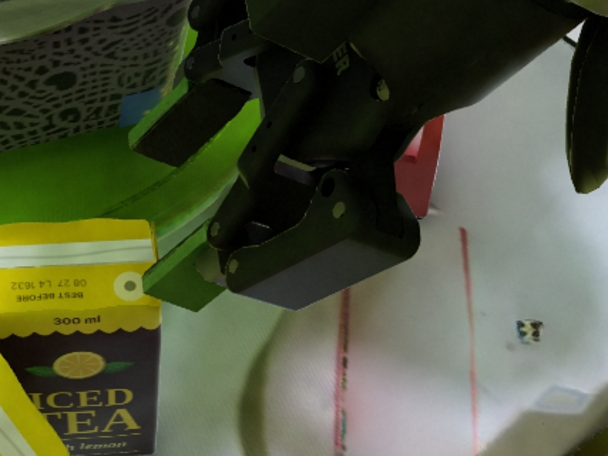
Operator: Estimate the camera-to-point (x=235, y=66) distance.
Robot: 41.0 cm
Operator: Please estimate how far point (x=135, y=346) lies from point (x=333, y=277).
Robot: 12.1 cm
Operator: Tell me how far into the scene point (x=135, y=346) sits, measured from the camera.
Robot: 45.5 cm
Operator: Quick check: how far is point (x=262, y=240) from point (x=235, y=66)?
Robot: 6.4 cm
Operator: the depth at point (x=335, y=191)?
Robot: 34.6 cm
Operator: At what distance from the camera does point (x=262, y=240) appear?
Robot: 38.7 cm
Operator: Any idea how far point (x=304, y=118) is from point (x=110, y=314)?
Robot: 11.5 cm
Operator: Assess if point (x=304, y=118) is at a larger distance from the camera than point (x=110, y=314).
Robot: No
